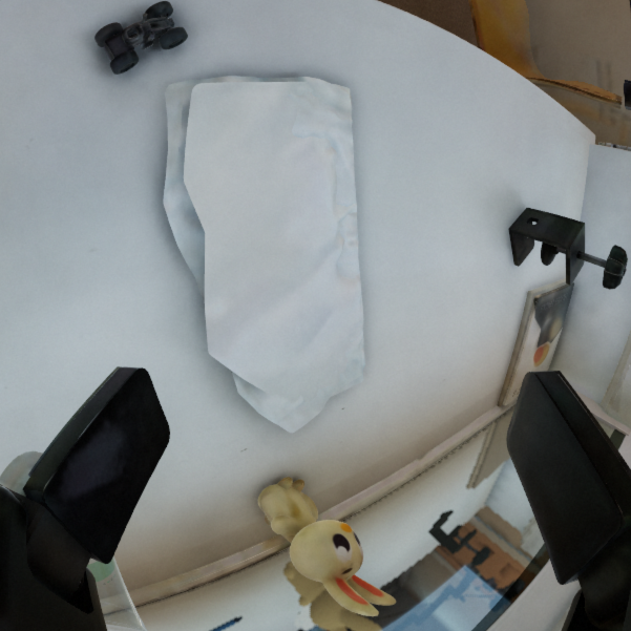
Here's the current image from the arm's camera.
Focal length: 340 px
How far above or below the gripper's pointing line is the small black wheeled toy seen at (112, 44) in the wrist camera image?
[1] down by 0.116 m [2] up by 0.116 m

2

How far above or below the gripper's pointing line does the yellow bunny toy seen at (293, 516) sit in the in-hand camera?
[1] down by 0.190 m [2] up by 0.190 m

1

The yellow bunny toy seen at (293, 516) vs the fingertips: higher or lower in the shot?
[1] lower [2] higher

1

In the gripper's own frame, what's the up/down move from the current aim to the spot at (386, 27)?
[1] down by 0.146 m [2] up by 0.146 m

2

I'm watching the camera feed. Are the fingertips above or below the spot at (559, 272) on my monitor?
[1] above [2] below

2

